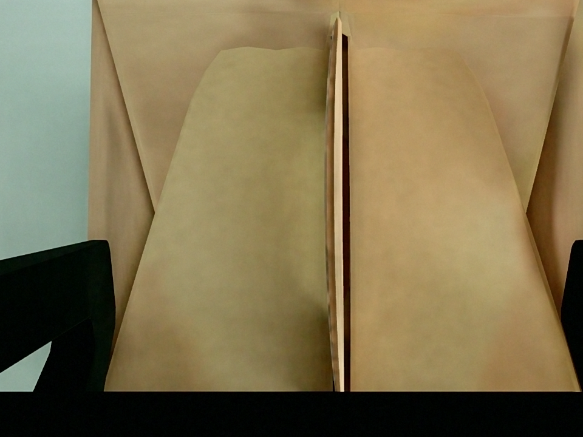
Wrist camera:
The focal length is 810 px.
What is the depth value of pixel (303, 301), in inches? Approx. 5.8 in
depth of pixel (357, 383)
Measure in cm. Approx. 14.8 cm
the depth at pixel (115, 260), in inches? Approx. 6.1 in
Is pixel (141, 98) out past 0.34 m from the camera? Nope
